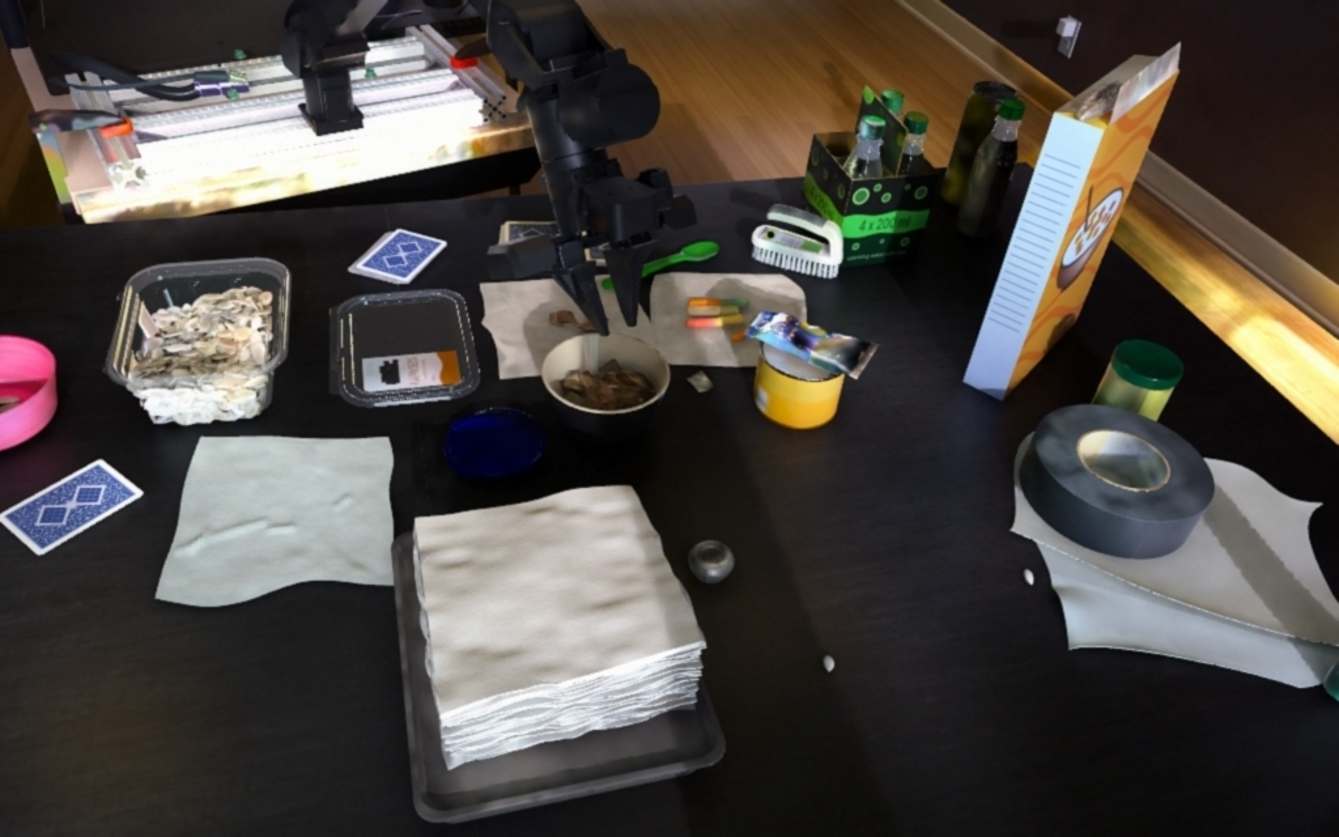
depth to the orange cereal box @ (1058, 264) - 0.930 meters
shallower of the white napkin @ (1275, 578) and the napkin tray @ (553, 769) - the napkin tray
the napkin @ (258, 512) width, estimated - 0.169 meters
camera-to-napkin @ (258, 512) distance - 0.829 meters
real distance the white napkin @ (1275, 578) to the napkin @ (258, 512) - 0.851 meters
